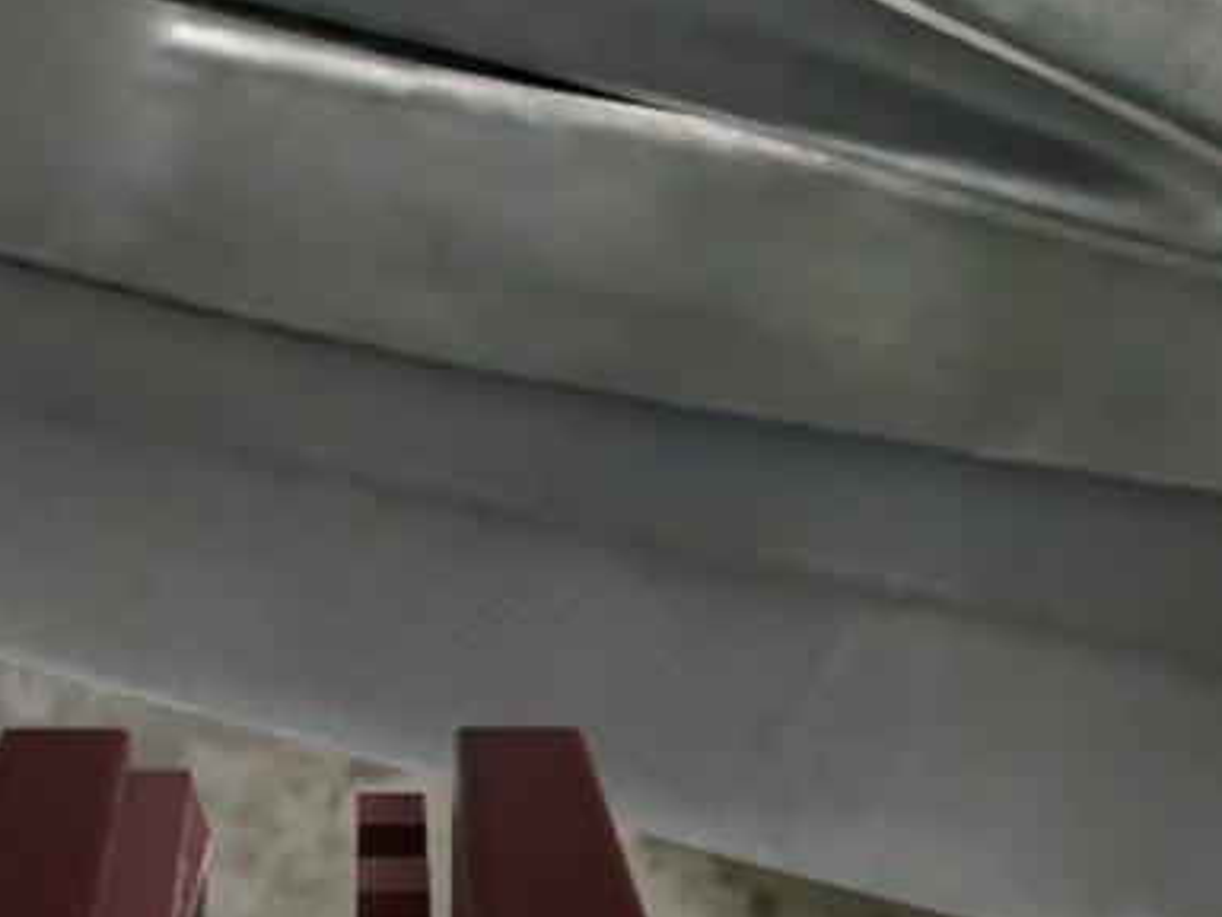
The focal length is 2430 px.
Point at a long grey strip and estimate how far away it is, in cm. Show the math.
Location: (243, 160)
Edges: (386, 352), (444, 70)
Size in the image = sqrt((444 - 386)^2 + (352 - 70)^2) = 288 px
Physical size: about 4.9 cm
Distance from the camera = focal length * physical size / size in the image = 2430 * 4.9 / 288 = 41.3 cm
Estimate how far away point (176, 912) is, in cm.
6.5
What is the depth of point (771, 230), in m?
0.409
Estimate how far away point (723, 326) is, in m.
0.408
